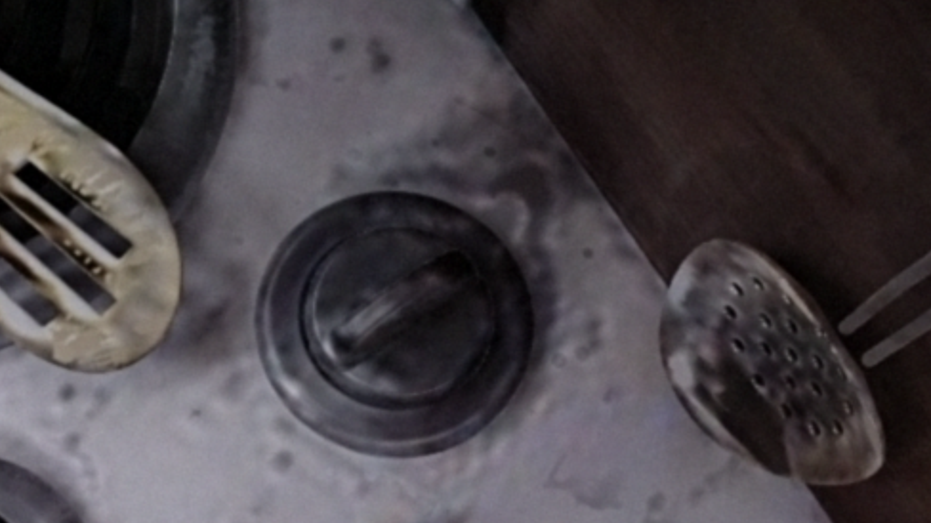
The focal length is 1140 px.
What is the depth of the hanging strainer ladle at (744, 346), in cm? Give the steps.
True span ≈ 4.5 cm
Opposite edges: (687, 259), (835, 484)
Span in pixels = √((835 − 687)² + (484 − 259)²) = 269 px
Distance from the camera = focal length × true span ÷ span in pixels = 1140 × 4.5 ÷ 269 = 19.1 cm
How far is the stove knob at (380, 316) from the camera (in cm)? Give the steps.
True span ≈ 3.5 cm
Opposite edges: (305, 316), (494, 316)
Span in pixels = 494 − 305 = 189 px
Distance from the camera = focal length × true span ÷ span in pixels = 1140 × 3.5 ÷ 189 = 21.1 cm
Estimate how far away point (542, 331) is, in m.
0.230
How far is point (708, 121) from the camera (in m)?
0.186
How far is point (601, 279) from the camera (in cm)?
23.4
